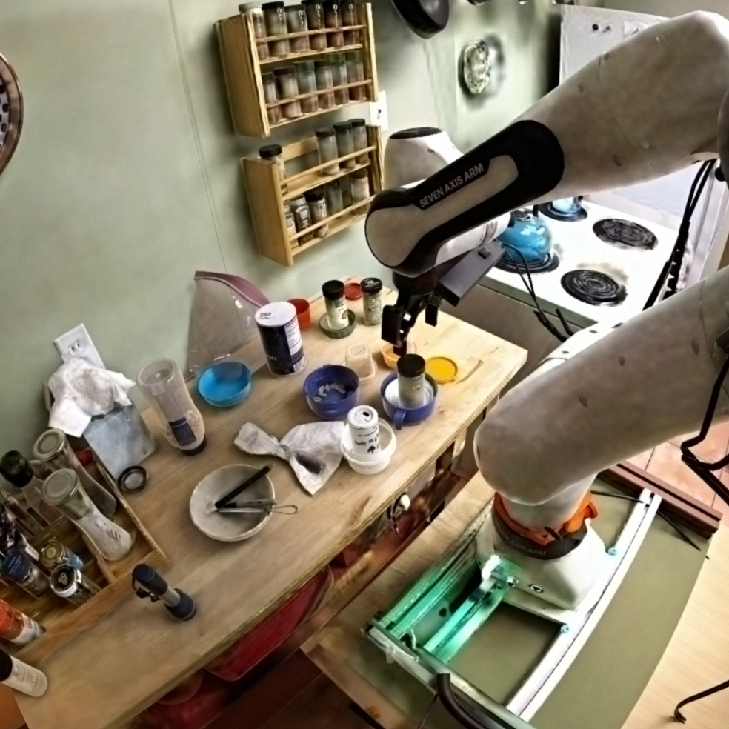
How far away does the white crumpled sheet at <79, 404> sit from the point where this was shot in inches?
Judging by eye, the white crumpled sheet at <79, 404> is 28.2 inches from the camera.
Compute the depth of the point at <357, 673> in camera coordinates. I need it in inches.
The depth of the point at <357, 673> is 22.3 inches.
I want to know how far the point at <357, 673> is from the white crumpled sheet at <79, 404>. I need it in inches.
The 3D distance between the point at <357, 673> and the white crumpled sheet at <79, 404> comes to 25.2 inches.
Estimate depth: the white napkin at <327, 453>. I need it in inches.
The distance from the camera to the white napkin at <327, 453> is 31.5 inches.
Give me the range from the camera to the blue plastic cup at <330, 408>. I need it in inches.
The blue plastic cup at <330, 408> sits 33.6 inches from the camera.
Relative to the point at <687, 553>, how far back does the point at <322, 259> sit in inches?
Along the optical axis, the point at <322, 259> lies beyond the point at <687, 553> by 21.9 inches.
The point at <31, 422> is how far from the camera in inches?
The distance between the lens and the point at <31, 422> is 29.0 inches.
